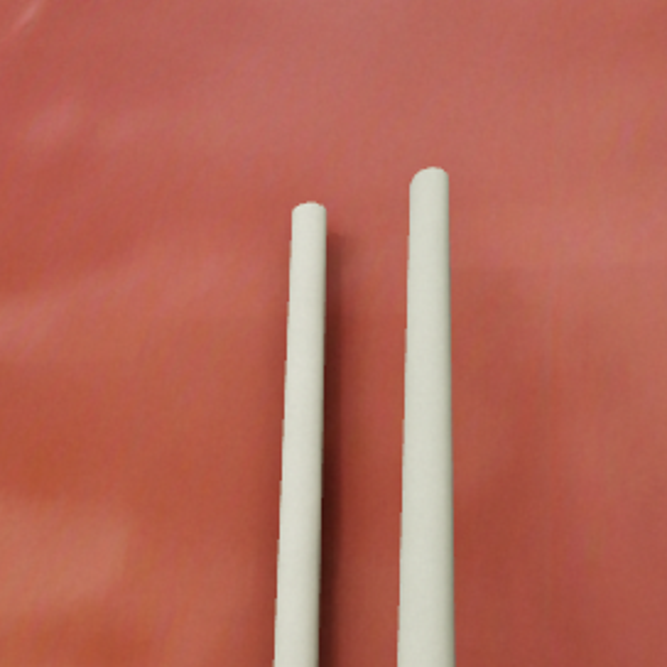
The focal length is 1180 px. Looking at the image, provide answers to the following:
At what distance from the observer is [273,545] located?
216 mm

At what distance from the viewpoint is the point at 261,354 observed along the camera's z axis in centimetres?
24.6

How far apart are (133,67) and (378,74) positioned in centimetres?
6.8

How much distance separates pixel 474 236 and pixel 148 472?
8.4 cm

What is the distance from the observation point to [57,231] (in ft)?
0.939

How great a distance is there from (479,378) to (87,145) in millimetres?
129

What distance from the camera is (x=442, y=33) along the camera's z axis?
0.300m

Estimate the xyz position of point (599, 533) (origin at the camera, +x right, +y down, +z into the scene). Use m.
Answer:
(0.046, 0.035, 0.201)

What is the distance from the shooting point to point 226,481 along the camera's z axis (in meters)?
0.228

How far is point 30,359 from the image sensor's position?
0.858ft

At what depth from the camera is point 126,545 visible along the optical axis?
0.735 ft

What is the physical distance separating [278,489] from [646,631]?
0.074m

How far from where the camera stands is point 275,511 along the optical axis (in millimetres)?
221

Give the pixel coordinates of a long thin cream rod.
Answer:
[427, 506]

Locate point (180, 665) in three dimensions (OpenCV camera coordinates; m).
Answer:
(-0.027, 0.058, 0.205)
